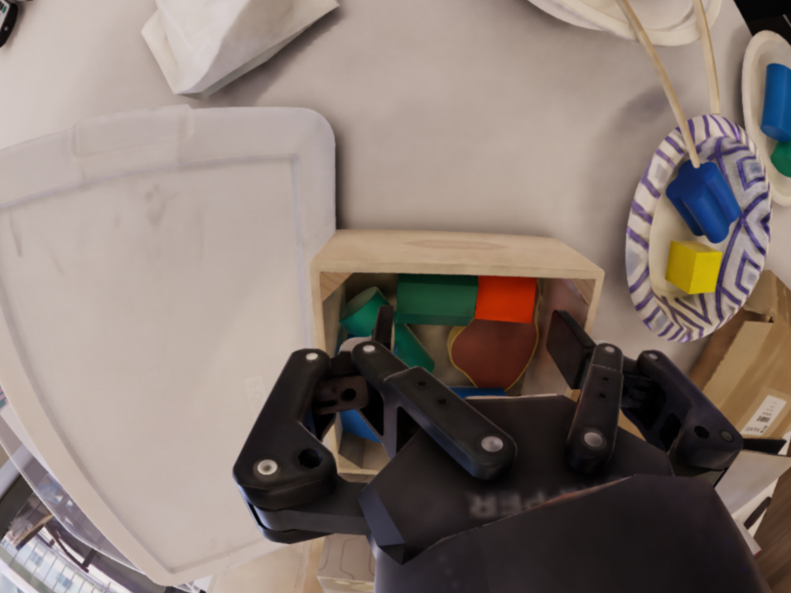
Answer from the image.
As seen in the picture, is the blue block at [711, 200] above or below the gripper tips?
above

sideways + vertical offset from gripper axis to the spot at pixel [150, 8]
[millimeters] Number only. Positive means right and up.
[-203, 200]

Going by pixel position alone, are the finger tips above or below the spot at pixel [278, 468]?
above

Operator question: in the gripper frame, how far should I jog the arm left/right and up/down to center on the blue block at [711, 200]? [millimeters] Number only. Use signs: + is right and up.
[149, 71]

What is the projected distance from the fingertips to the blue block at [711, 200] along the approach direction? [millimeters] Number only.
6

